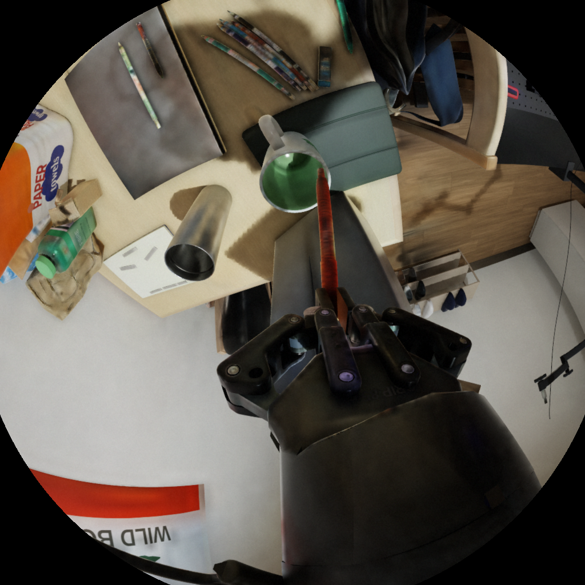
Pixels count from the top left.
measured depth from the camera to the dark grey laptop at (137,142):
0.258 metres
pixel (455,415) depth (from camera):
0.032 metres
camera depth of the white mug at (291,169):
0.343 metres
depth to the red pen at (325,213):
0.173 metres
